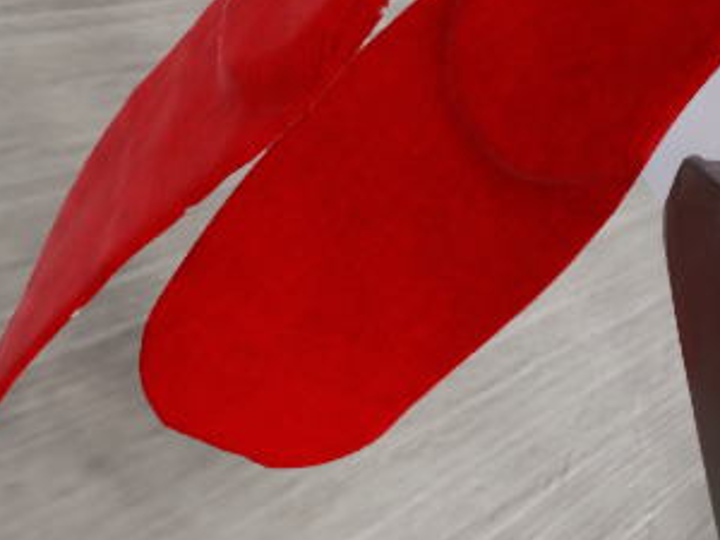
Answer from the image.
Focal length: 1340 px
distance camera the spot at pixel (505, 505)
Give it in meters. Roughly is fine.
The depth is 0.44 meters.

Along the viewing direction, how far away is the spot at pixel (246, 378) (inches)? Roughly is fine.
13 inches from the camera.

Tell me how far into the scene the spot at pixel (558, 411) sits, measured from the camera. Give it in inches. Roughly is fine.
Looks like 19 inches.

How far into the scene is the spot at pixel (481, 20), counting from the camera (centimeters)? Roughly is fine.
27 centimeters, roughly.

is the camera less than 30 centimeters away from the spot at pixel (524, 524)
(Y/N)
N

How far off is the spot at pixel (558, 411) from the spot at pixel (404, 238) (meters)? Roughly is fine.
I get 0.21 meters.

